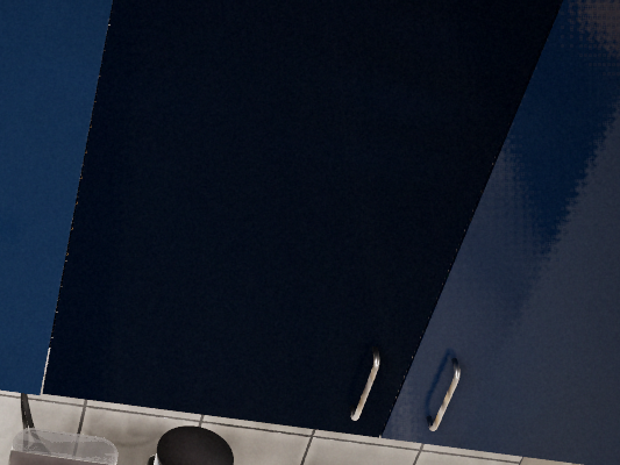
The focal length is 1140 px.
Question: Please tell me the depth of point 88,106 as seen from the camera.
1. 1.19 meters
2. 0.73 meters
Answer: 1

Question: depth of point 189,177
1. 1.25 meters
2. 2.66 meters
Answer: 1

Question: ok so point 164,152 and point 118,390, which one is further away from the camera in this shot
1. point 118,390
2. point 164,152
Answer: 1

Question: I'd like the distance from the camera to point 220,245.
1. 1.31 meters
2. 3.70 meters
3. 6.21 meters
4. 2.20 meters
Answer: 1

Question: How far into the scene is point 283,414, counting from the camera?
1. 2.82 meters
2. 1.47 meters
Answer: 2

Question: How far into the scene is point 586,172, counting from the camera?
1. 0.37 meters
2. 1.30 meters
3. 0.20 meters
4. 0.70 meters
Answer: 2

Question: What is the direct line distance between point 118,390 and point 88,106?
1. 0.40 meters
2. 0.09 meters
3. 0.19 meters
4. 0.04 meters
Answer: 1

